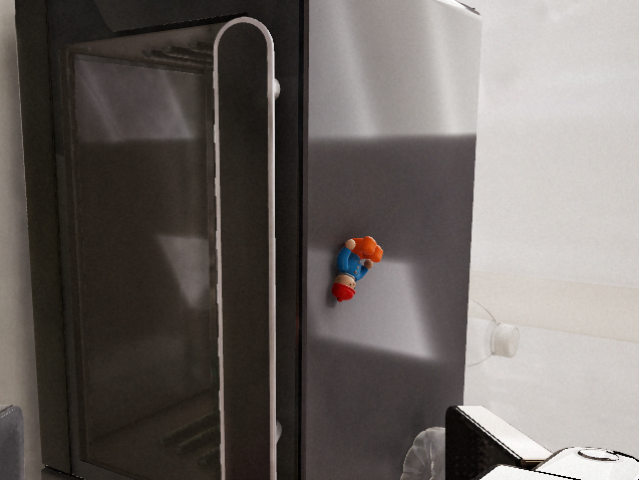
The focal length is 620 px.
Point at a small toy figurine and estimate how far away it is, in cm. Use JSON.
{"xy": [343, 288], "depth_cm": 28.8}
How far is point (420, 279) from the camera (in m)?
0.370
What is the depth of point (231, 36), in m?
0.236
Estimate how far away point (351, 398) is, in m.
0.318
